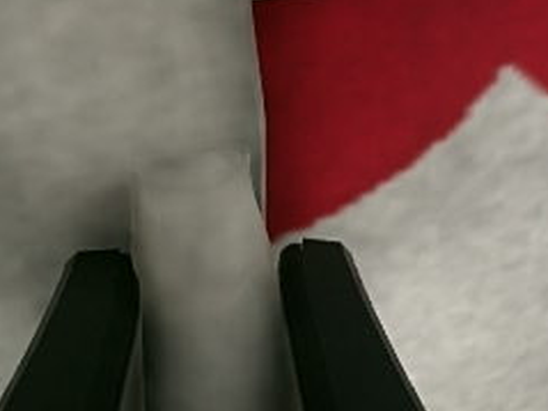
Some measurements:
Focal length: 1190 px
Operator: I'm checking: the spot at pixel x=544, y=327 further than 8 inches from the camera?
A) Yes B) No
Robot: B
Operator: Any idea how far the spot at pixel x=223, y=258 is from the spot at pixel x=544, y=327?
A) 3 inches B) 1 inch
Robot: A
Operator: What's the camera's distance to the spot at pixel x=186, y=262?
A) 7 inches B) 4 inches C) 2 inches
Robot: B
